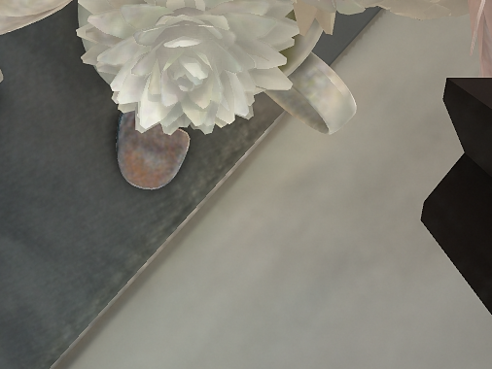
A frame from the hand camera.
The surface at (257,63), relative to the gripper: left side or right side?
Right.
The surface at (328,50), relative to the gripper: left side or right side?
Right.
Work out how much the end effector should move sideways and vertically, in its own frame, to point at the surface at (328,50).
0.125 metres to the right, 0.082 metres down.
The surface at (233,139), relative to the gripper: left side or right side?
Right.
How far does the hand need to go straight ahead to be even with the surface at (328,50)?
About 0.413 metres.
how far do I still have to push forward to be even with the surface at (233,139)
About 0.386 metres.
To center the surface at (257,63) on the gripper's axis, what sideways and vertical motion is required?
0.032 metres to the right, 0.021 metres down.
